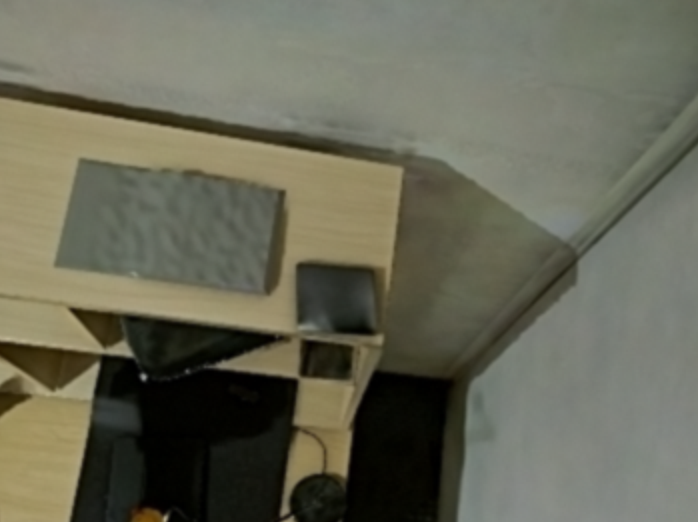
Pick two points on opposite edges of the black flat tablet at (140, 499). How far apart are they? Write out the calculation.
Actual size ≈ 17.8 cm
Endpoints: (108, 497), (199, 504)
Size in the image = √((199 − 108)² + (504 − 497)²) = 91 px
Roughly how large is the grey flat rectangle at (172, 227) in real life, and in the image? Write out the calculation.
Actual size ≈ 25.7 cm
Endpoints: (66, 212), (277, 242)
Size in the image = √((277 − 66)² + (242 − 212)²) = 213 px
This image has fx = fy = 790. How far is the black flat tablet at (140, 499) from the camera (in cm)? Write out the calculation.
Depth = focal length × actual size ÷ size in the image = 790 × 17.8 ÷ 91 = 154.5 cm
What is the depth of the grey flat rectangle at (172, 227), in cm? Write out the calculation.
Depth = focal length × actual size ÷ size in the image = 790 × 25.7 ÷ 213 = 95.3 cm
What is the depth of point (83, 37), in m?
0.929
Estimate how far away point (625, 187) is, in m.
1.175
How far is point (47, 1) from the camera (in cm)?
87.2
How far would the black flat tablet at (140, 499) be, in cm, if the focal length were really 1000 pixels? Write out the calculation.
Depth = focal length × actual size ÷ size in the image = 1000 × 17.8 ÷ 91 = 195.6 cm
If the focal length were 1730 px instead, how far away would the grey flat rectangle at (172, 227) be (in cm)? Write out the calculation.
Depth = focal length × actual size ÷ size in the image = 1730 × 25.7 ÷ 213 = 208.7 cm
